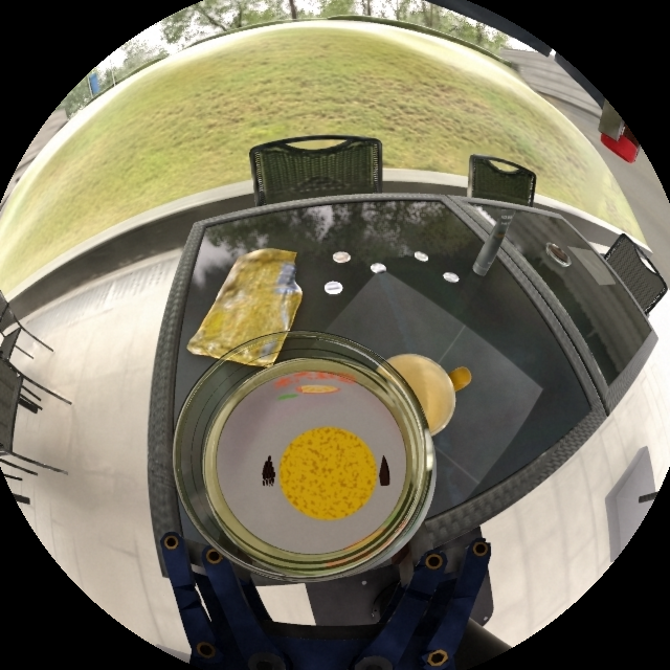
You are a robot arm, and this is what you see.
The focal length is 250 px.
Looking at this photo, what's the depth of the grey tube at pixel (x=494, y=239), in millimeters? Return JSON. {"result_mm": 381}
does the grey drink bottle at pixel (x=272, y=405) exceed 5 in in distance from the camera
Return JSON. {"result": false}
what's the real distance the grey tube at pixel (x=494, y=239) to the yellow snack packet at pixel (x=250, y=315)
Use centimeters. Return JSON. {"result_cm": 46.5}
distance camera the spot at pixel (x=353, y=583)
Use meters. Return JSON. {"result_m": 0.390}
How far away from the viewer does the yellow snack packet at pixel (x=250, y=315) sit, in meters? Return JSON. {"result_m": 0.379}
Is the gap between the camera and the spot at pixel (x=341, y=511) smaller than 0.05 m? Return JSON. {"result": false}
